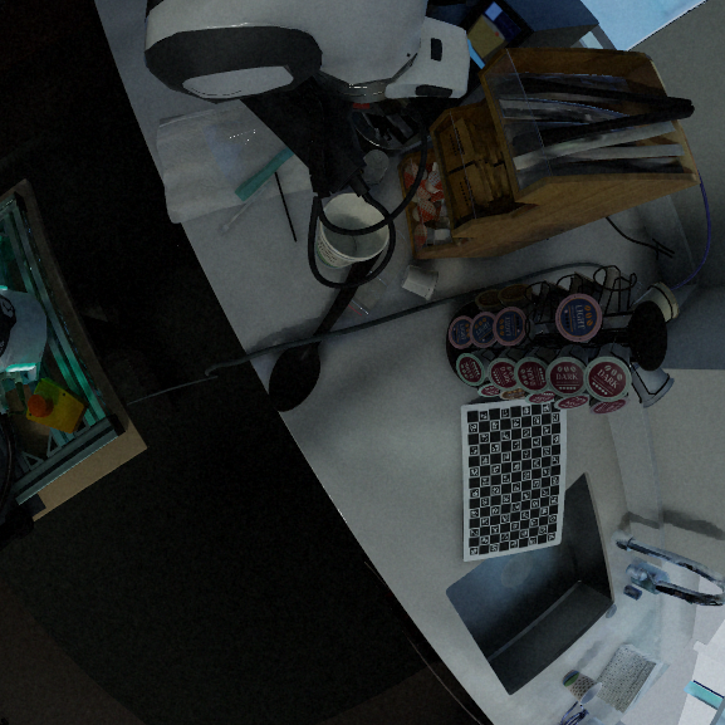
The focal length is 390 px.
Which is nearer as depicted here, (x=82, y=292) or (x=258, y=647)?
(x=82, y=292)

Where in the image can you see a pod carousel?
(503, 323)

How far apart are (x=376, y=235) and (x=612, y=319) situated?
1.068 feet

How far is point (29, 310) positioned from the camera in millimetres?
457

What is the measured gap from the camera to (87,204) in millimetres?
1166

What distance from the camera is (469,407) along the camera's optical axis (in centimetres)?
63.9

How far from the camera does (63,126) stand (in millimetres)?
1098

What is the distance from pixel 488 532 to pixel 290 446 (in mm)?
926

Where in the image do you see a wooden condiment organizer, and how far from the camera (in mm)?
(550, 211), 394 mm

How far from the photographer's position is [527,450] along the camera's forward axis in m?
0.636

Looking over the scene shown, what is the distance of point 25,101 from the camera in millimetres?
1015

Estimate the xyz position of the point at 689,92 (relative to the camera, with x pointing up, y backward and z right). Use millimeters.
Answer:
(601, -501, 747)

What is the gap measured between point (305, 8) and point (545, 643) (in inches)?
52.48

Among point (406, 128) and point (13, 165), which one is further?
point (13, 165)

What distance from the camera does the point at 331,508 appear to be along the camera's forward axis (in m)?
1.469

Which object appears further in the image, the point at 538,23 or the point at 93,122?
the point at 93,122

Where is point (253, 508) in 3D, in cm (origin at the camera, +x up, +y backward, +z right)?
(-56.1, -138.1, -41.6)

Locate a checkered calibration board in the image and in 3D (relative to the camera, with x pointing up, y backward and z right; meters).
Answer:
[513, 459], at (-0.171, -0.637, 0.266)

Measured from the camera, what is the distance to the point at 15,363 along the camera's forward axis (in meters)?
0.424

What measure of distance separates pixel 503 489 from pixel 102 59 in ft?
7.332
